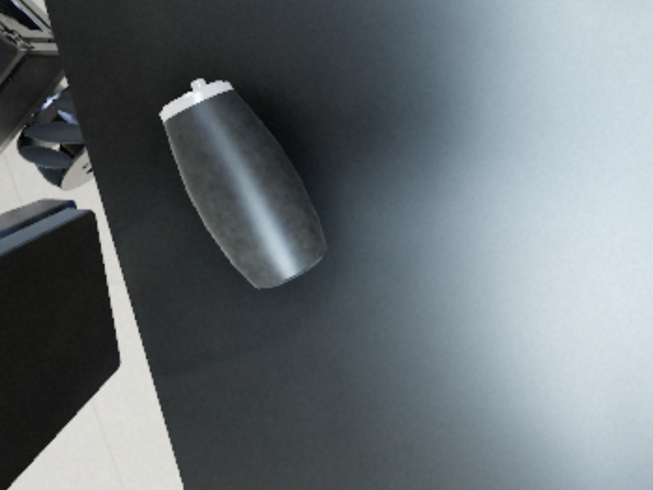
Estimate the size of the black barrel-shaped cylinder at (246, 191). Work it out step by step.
Real size: about 4.9 cm
Endpoints: (187, 93), (297, 276)
Size in the image = sqrt((297 - 187)^2 + (276 - 93)^2) = 214 px
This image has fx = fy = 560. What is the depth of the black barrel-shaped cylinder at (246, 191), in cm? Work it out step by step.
Distance = focal length * real size / size in the image = 560 * 4.9 / 214 = 12.8 cm
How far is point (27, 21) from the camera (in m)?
0.641
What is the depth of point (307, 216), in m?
0.142
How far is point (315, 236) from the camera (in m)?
0.144
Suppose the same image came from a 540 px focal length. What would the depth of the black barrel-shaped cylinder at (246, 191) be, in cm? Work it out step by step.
Distance = focal length * real size / size in the image = 540 * 4.9 / 214 = 12.4 cm
